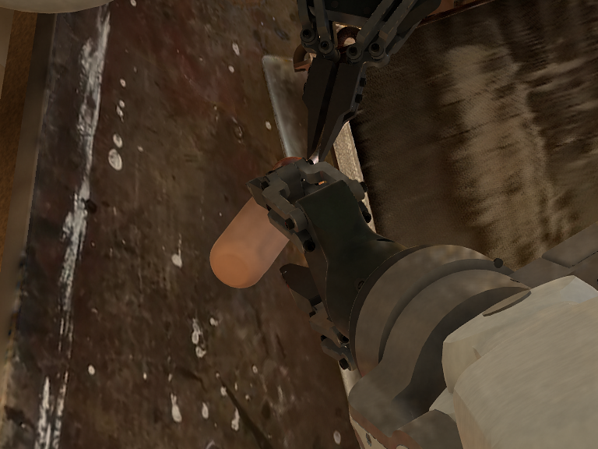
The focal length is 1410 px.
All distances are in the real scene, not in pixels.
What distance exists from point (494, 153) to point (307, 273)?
0.23 metres

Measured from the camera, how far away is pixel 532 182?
0.92 m

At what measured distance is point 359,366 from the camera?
1.887 ft

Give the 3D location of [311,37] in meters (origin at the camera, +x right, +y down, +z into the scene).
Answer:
(0.008, -0.110, 0.829)

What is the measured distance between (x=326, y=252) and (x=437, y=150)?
1.093ft

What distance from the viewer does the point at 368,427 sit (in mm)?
518

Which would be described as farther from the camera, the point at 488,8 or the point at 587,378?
the point at 488,8

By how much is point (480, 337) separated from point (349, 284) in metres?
0.14

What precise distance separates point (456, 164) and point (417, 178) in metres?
0.03

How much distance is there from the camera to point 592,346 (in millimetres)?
338

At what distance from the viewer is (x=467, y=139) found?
945 millimetres

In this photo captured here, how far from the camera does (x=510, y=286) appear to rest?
0.54 metres

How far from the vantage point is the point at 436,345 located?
528 millimetres

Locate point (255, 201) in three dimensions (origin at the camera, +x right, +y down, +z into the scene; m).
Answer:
(-0.022, -0.012, 0.730)

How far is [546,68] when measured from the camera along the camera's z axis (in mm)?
915

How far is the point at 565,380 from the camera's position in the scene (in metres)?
0.31

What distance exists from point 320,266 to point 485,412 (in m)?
0.33

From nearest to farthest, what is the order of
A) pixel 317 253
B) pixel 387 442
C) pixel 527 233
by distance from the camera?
pixel 387 442 → pixel 317 253 → pixel 527 233

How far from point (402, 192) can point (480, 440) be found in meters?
0.65

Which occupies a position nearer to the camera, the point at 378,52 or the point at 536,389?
the point at 536,389

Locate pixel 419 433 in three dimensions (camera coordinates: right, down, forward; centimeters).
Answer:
(4.0, 7.0, 47.3)

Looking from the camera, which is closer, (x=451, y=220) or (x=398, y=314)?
(x=398, y=314)

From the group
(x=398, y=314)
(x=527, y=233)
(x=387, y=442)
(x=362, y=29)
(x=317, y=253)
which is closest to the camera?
(x=387, y=442)
